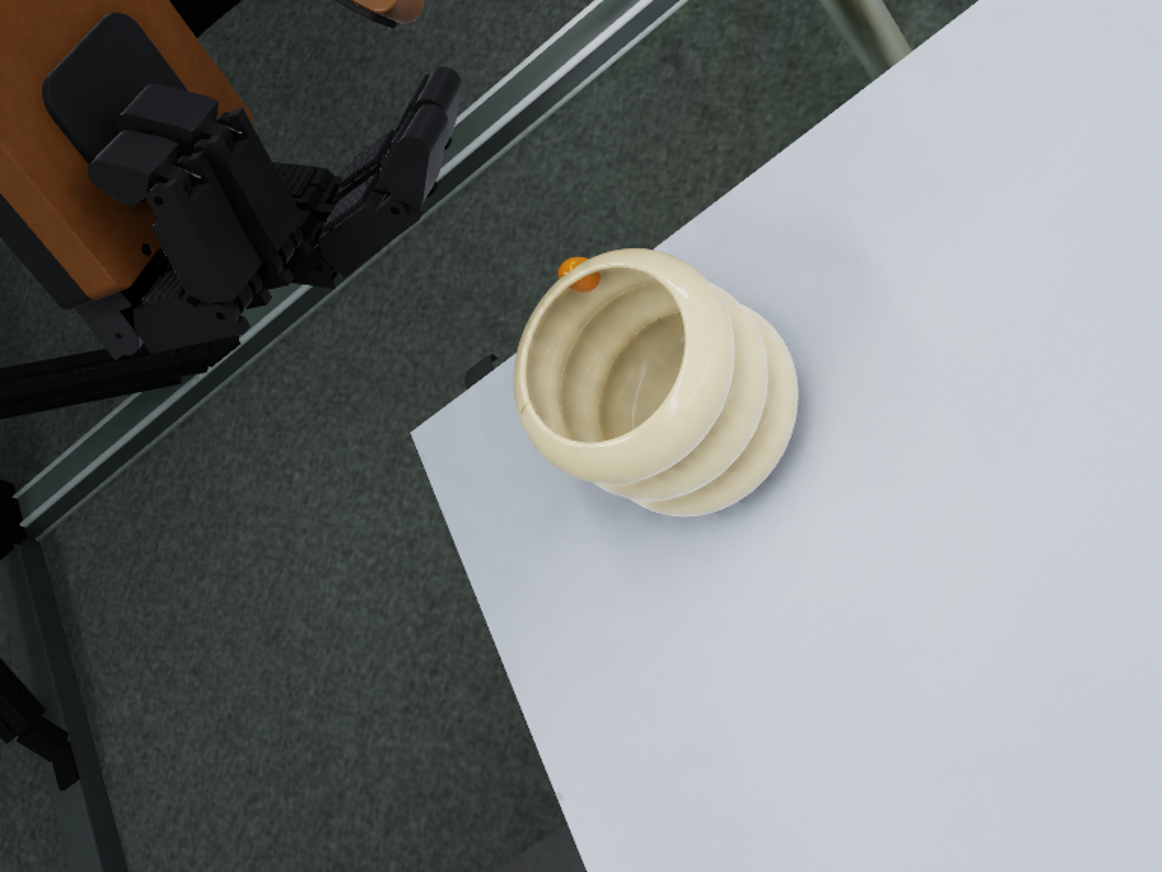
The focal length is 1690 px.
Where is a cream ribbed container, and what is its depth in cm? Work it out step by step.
Location: (689, 370)
Opposite edges: (529, 319), (786, 448)
Size in pixels = √((786 − 529)² + (448 − 319)²) = 288 px
Physical size ≈ 12.9 cm
Distance from the camera = focal length × physical size / size in pixels = 1690 × 12.9 / 288 = 75.7 cm
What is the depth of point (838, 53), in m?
1.580
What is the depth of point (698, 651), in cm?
77.8
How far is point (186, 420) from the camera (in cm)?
191.6
